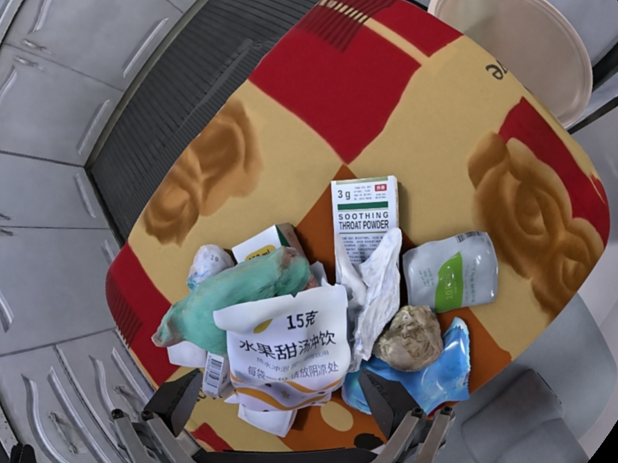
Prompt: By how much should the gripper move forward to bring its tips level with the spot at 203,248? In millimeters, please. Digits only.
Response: 115

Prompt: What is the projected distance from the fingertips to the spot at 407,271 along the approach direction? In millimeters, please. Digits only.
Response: 36

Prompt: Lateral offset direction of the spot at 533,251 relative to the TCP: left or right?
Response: right

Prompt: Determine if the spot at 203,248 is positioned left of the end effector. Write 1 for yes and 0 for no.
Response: 1

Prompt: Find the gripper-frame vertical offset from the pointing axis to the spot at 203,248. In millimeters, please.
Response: 70 up

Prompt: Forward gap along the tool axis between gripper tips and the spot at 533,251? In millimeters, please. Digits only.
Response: 5

